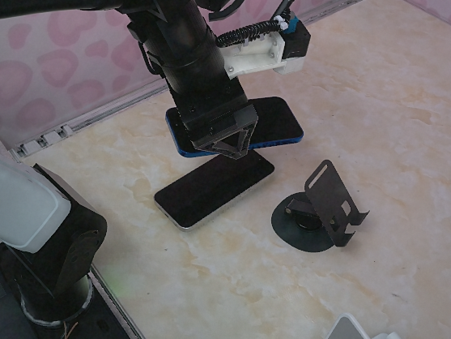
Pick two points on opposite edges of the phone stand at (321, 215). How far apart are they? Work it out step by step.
True size ≈ 8.8 cm
Endpoints: (291, 245), (347, 190)
Size in the image = sqrt((347 - 291)^2 + (245 - 190)^2) = 78 px
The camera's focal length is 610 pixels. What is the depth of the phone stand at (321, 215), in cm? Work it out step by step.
Depth = focal length * true size / size in the image = 610 * 8.8 / 78 = 68.8 cm
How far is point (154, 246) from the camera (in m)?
0.685
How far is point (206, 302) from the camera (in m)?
0.632
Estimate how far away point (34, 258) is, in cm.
50.8
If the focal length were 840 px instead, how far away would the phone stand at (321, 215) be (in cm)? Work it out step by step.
Depth = focal length * true size / size in the image = 840 * 8.8 / 78 = 94.8 cm
